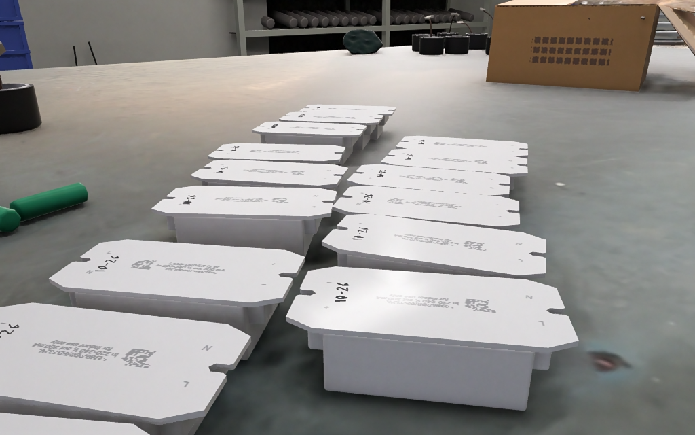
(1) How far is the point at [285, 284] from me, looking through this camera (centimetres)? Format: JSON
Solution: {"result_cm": 18}
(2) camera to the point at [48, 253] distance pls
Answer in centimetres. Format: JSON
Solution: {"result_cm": 25}
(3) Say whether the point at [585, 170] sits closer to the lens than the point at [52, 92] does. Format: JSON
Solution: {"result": true}
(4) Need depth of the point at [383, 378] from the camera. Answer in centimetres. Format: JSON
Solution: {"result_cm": 16}
